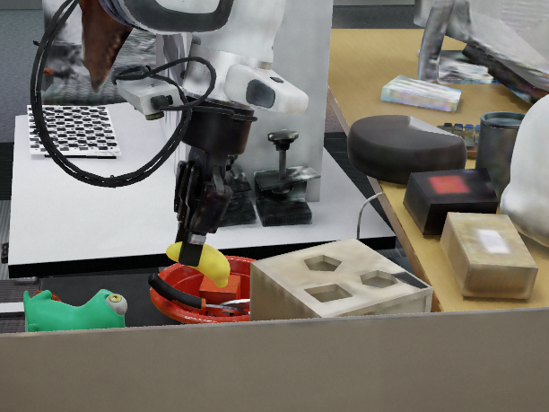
Where along the depth axis is the tan small box seen at (475, 259), counting from the camera?
Answer: About 1.24 m.
The toy banana seen at (213, 264) vs the point at (308, 29), which is nearer the lens?
Answer: The toy banana seen at (213, 264).
Does the gap between the lens and the black table clamp seen at (283, 205) exceed 0.7 m?
Answer: Yes.
How far into the scene is the point at (347, 101), counting from the camera?
Answer: About 2.00 m.
The point at (118, 47) — depth?
Answer: About 1.85 m.
